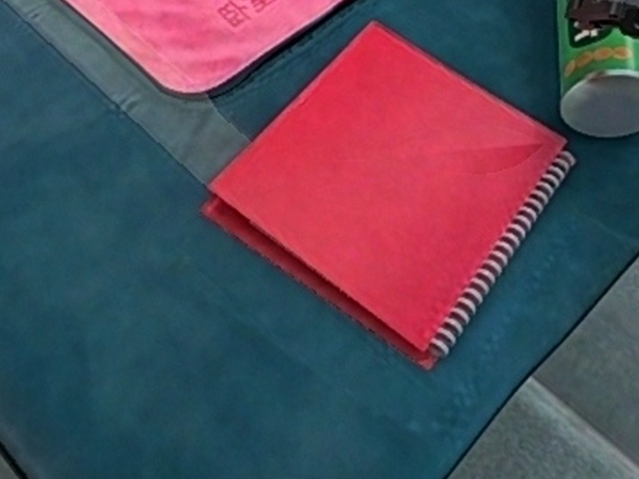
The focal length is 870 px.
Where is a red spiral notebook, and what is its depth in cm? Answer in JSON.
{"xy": [319, 191], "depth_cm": 58.5}
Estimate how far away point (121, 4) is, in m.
0.696
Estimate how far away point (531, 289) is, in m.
0.574
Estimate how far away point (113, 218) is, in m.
0.582
